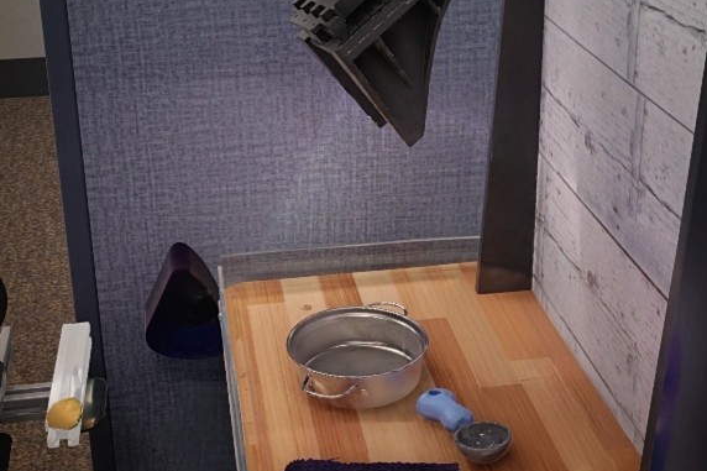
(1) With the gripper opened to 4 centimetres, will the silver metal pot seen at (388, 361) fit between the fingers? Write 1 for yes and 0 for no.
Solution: 0
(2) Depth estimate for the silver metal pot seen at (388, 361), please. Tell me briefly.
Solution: 83.7 centimetres from the camera.
